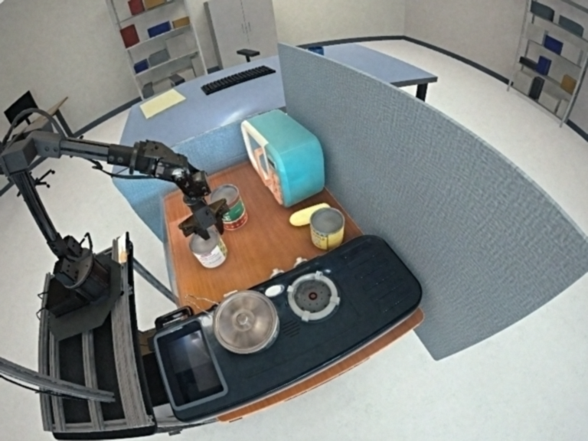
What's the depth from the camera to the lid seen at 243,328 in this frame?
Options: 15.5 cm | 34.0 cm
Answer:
34.0 cm
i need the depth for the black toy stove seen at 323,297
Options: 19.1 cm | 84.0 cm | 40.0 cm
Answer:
40.0 cm
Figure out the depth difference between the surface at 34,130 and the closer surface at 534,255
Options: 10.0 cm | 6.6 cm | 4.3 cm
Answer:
4.3 cm
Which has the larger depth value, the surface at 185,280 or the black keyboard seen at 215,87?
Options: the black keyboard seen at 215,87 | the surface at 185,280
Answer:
the black keyboard seen at 215,87
